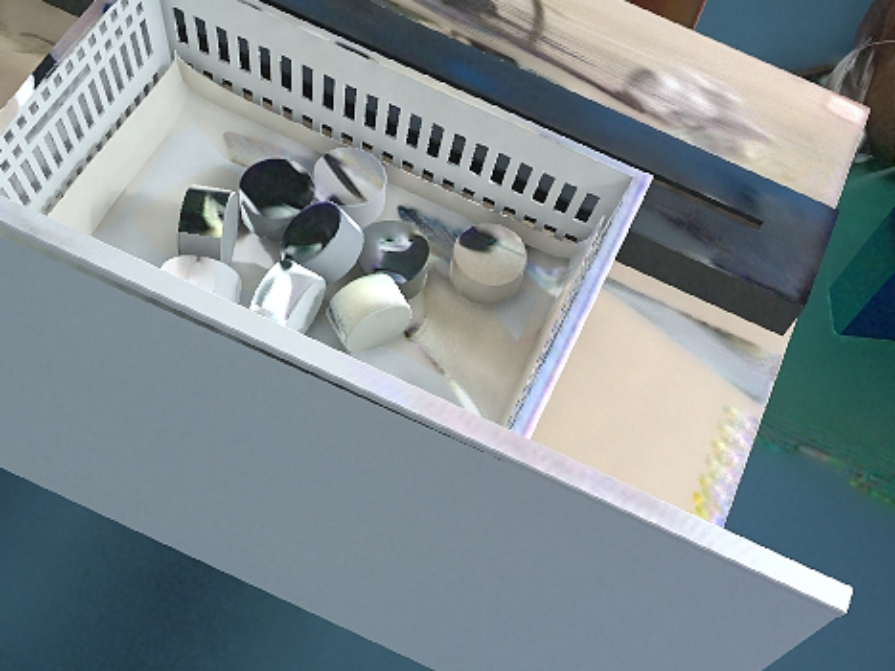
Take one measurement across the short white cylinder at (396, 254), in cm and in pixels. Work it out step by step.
Real span ≈ 5.3 cm
Edges: (364, 235), (427, 274)
Span in pixels = √((427 - 364)² + (274 - 235)²) = 74 px
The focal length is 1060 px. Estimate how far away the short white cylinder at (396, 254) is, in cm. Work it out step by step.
Depth = focal length × real span / span in pixels = 1060 × 5.3 / 74 = 75.9 cm
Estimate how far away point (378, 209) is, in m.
0.796
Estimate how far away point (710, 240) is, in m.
0.793
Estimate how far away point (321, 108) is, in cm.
78.7
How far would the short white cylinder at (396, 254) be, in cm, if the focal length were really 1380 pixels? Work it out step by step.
Depth = focal length × real span / span in pixels = 1380 × 5.3 / 74 = 98.8 cm
